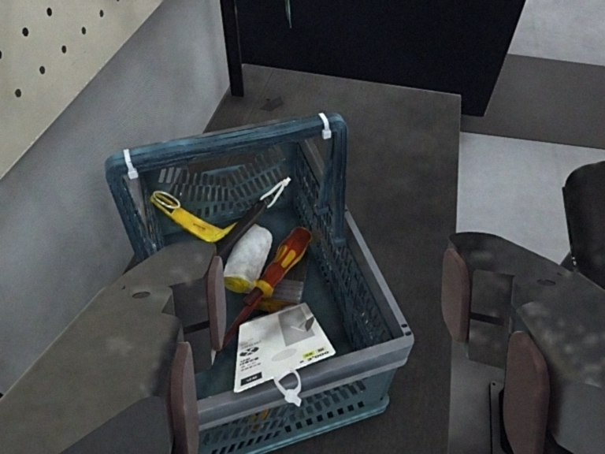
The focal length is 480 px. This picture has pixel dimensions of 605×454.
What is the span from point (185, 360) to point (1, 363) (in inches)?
15.23

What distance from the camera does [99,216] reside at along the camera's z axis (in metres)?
0.515

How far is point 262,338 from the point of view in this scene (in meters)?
0.429

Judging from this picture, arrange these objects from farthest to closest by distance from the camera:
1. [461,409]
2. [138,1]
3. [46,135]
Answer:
1. [461,409]
2. [138,1]
3. [46,135]

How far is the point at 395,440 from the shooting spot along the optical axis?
1.534ft

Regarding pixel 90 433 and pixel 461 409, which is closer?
pixel 90 433

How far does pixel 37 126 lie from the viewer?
13.81 inches

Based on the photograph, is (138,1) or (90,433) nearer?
(90,433)

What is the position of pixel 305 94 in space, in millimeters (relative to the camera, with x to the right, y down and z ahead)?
(5, -233, 835)

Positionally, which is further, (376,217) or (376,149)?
(376,149)

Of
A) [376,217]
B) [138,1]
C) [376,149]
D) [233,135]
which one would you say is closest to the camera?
[233,135]

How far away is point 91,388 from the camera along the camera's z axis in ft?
0.302

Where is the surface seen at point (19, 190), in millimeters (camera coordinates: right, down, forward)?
(-233, -30, 391)

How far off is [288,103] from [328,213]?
0.378 meters

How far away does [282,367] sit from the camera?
342 mm

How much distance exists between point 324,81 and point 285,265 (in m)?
0.442

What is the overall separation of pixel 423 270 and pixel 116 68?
42.3 cm

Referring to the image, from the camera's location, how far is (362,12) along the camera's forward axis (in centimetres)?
174.3

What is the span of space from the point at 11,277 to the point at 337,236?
0.931 feet

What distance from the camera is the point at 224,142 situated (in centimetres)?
34.9

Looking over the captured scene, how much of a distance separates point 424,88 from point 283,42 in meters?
0.592

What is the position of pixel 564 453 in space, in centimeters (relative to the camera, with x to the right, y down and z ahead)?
(5.4, 4.7, 9.8)

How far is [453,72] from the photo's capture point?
6.032ft
